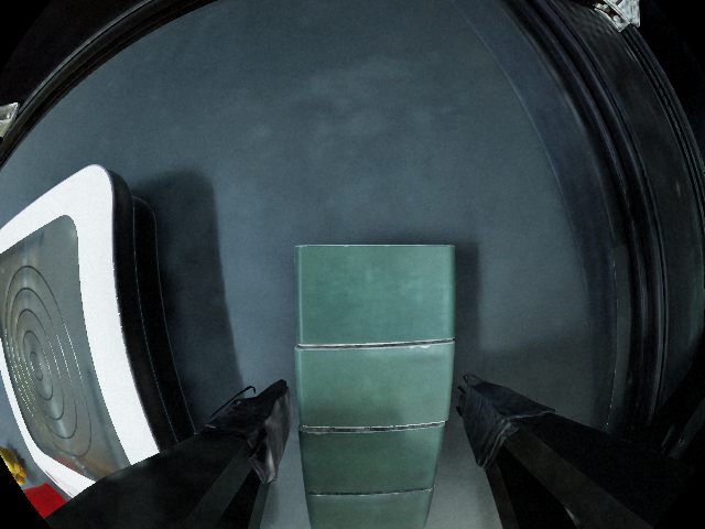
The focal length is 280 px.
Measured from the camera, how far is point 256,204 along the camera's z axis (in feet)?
0.312

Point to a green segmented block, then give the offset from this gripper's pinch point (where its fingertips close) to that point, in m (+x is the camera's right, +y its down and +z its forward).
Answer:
(376, 457), offset (-0.001, 0.009, -0.024)

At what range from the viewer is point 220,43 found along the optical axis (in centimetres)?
9.7

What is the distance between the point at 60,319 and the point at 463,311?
15.2cm

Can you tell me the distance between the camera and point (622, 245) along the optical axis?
3.84 inches

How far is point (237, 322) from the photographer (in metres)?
0.094

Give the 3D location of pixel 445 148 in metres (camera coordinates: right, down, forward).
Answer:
(0.036, -0.045, 0.097)

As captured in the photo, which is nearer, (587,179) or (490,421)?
(490,421)

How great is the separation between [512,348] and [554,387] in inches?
1.45

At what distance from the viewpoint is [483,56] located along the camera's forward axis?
9.9cm

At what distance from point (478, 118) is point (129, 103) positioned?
0.175 metres

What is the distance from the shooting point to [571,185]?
9.9cm

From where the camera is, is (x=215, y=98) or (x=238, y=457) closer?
(x=238, y=457)

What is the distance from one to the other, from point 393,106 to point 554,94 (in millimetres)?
98

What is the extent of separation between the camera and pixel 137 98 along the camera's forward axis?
0.096 m

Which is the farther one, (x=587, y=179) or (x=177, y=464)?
(x=587, y=179)

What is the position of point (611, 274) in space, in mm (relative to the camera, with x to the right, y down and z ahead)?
(135, 5, 98)

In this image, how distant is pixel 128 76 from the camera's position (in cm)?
9.6
